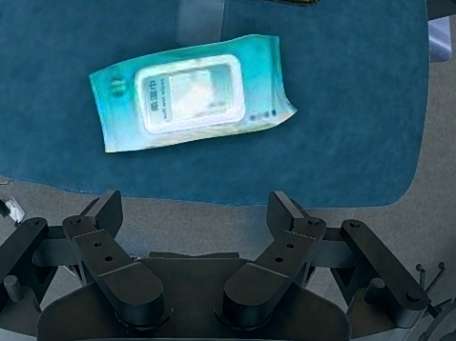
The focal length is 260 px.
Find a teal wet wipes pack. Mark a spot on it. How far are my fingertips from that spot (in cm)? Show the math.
Where the fingertips would meet: pixel (194, 203), depth ≈ 15.0 cm
Teal wet wipes pack: pixel (146, 100), depth ≈ 24.3 cm
Ahead = object depth - fingertip depth = 24.3 - 15.0 = 9.3 cm
Right of the fingertips ≈ -4.7 cm
Down from the fingertips ≈ -7.6 cm
Distance = sqrt(ahead^2 + right^2 + down^2) = sqrt(9.3^2 + (-4.7)^2 + (-7.6)^2) = 12.9 cm
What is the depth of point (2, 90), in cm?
28.7
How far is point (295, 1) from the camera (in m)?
0.265
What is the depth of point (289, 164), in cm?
30.4
